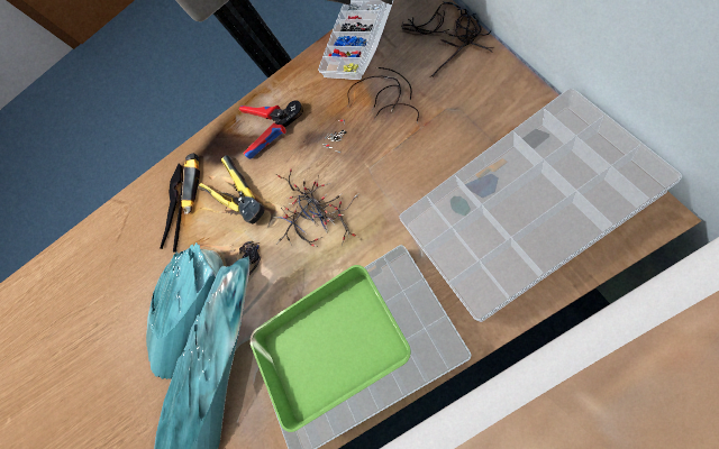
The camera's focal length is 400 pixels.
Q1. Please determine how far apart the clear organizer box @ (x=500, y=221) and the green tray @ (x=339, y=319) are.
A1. Estimated: 12.4in.

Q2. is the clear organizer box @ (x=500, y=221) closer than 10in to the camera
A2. no

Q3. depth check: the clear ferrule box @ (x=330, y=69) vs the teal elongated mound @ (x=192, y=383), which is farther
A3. The clear ferrule box lies farther out.

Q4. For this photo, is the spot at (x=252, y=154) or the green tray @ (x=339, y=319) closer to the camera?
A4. The green tray @ (x=339, y=319), I think.

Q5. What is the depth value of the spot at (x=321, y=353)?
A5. Roughly 27.2in.

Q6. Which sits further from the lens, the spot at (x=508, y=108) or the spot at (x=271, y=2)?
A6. Looks like the spot at (x=271, y=2).

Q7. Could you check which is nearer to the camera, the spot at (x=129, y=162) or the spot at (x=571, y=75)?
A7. That would be the spot at (x=571, y=75).

